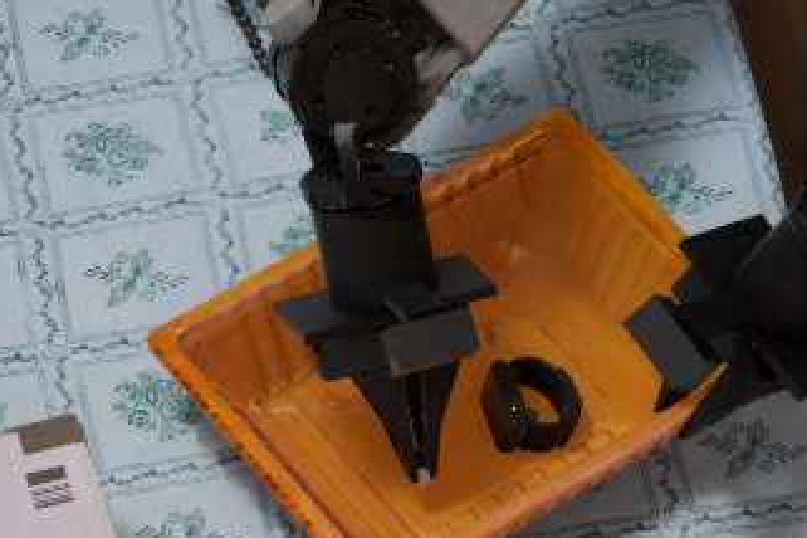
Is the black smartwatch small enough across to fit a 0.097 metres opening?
yes
